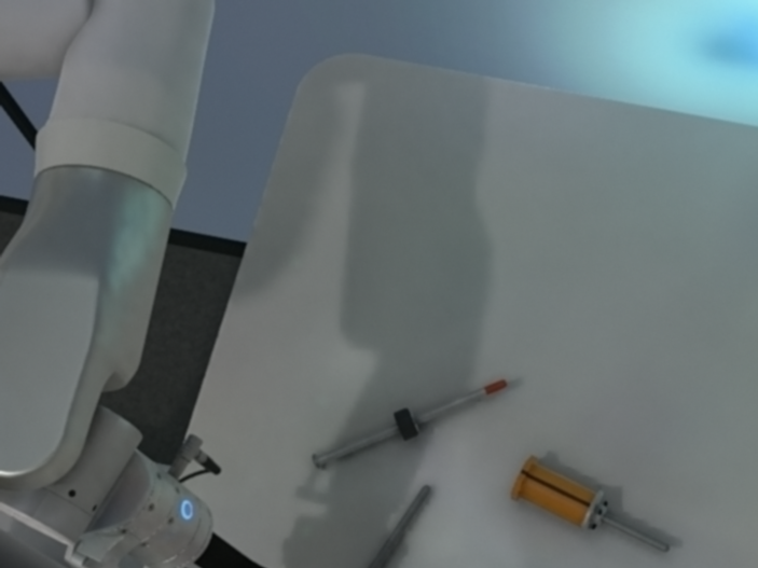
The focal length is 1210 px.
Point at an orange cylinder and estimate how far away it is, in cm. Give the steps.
Pixel: (536, 478)
Opposite edges: (517, 475), (668, 550)
Size in the image = √((668 - 517)² + (550 - 475)²) = 169 px
Real size ≈ 14.1 cm
Distance from the camera = focal length × real size / size in the image = 1210 × 14.1 / 169 = 101.0 cm
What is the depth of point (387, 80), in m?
1.182
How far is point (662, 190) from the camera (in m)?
1.145
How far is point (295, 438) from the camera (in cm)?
106.2
